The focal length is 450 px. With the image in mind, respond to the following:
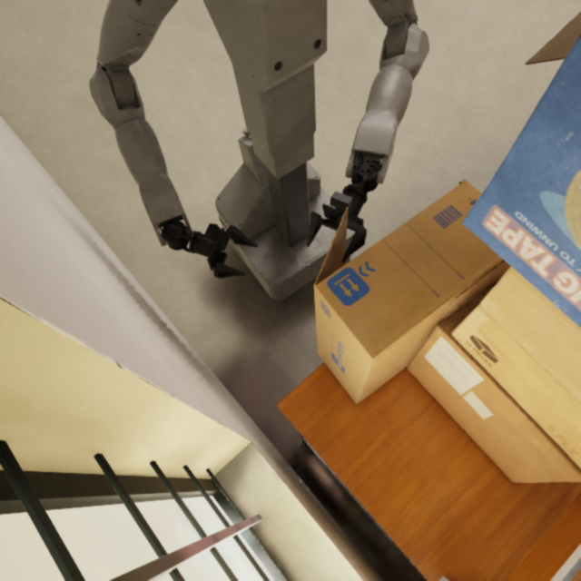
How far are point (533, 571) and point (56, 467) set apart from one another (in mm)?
759

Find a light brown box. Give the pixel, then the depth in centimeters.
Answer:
(533, 391), 74.7 centimeters

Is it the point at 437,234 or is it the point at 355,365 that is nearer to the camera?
the point at 437,234

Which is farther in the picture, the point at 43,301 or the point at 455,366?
the point at 455,366

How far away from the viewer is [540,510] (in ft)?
3.406

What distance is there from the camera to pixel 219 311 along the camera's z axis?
2253 mm

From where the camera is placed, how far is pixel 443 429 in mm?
1122

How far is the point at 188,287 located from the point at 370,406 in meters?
1.407

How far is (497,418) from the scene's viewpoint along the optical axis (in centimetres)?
90.9

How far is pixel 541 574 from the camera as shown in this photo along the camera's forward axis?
718mm

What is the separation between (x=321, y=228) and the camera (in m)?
2.119

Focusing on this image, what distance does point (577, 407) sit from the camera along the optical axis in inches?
26.34

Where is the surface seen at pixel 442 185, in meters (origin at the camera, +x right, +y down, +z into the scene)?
(0.825, -0.569, 2.450)

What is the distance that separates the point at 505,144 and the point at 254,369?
1.854 meters

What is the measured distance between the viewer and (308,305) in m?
2.233

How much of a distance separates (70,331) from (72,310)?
0.063m

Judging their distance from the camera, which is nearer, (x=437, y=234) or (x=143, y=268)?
(x=437, y=234)

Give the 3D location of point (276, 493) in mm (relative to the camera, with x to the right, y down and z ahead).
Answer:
(-30, 436, 970)
